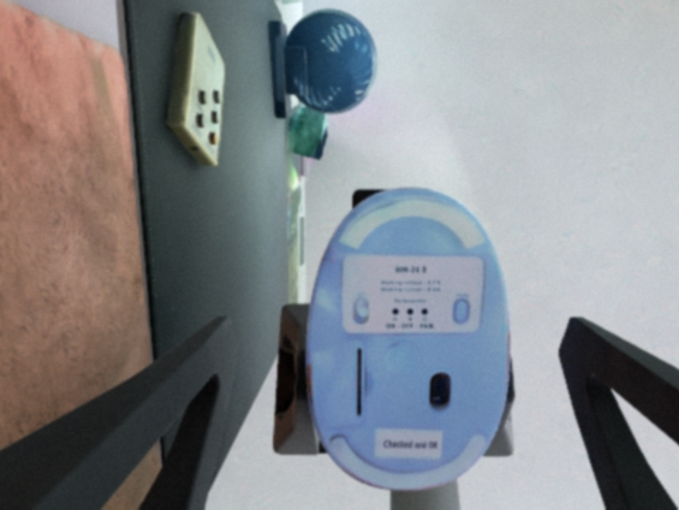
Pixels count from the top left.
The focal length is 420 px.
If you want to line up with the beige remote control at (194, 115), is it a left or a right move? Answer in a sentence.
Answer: The lateral correction needed for the beige remote control is to the left.
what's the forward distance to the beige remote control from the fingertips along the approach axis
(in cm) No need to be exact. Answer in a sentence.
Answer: Along the gripper's pointing direction, the beige remote control lies ahead of the fingertips by 17 centimeters.
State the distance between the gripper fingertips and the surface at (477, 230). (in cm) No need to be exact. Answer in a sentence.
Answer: The separation between the fingertips and the surface at (477, 230) measures 4 centimeters.
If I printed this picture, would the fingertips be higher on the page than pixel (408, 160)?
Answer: No.
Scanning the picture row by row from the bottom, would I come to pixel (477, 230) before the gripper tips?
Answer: No.
